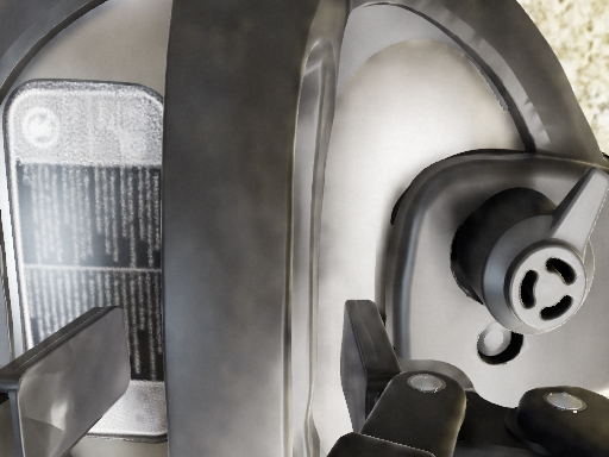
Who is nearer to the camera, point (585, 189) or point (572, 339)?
Point (585, 189).
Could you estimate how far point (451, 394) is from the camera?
7.9 cm.
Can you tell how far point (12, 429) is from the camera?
9.0 cm.
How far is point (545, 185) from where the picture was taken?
14.3 cm.
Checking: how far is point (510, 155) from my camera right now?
15.2 cm.
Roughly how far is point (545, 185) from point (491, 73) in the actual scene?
3.4 cm.
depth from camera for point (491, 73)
14.9 cm.
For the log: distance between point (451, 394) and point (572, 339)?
9.6 cm.
